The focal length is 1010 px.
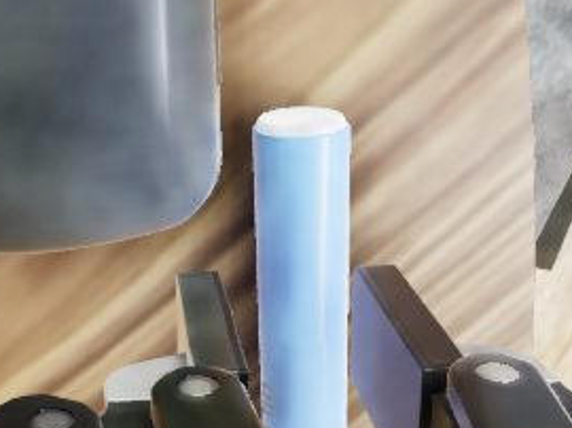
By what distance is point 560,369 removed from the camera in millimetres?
1353

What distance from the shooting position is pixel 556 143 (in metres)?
0.765

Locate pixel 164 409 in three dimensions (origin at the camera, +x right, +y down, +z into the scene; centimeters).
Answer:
(-1.4, 2.3, 11.9)

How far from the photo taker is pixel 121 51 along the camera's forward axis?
155mm

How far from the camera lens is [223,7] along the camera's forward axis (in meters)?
0.189

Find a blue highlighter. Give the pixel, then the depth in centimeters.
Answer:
(308, 388), 19.8 centimeters

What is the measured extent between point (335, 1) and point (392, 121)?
0.026m

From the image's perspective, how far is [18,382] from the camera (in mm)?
205

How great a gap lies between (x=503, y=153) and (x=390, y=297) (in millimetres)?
60

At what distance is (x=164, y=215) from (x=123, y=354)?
0.046 meters

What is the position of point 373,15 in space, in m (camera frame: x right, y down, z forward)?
(0.016, -0.037, 0.194)

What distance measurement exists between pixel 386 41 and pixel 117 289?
7.1cm

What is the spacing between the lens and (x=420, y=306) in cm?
15.7

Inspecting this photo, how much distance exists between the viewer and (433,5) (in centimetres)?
19.6

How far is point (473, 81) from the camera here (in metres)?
0.202
